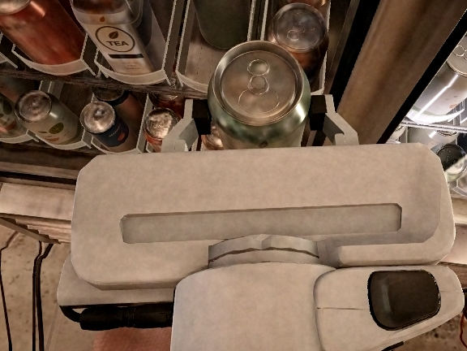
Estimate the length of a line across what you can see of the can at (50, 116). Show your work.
Real size ≈ 6.6 cm
Endpoints: (38, 135), (61, 101)
Apparent size = √((61 − 38)² + (135 − 101)²) = 41 px
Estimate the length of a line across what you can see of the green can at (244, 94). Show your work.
Real size ≈ 6.3 cm
Endpoints: (207, 94), (310, 94)
Apparent size = 310 − 207 = 103 px
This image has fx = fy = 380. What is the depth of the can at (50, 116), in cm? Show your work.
Distance from the camera = focal length × real size ÷ apparent size = 380 × 6.6 ÷ 41 = 61.2 cm
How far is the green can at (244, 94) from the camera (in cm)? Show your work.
Distance from the camera = focal length × real size ÷ apparent size = 380 × 6.3 ÷ 103 = 23.2 cm
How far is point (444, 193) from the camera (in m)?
0.198
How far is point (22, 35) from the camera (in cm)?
38.8
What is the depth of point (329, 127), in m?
0.245
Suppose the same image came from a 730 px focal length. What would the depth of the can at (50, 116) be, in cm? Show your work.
Distance from the camera = focal length × real size ÷ apparent size = 730 × 6.6 ÷ 41 = 117.5 cm
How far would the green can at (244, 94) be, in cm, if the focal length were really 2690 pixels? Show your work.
Distance from the camera = focal length × real size ÷ apparent size = 2690 × 6.3 ÷ 103 = 164.5 cm
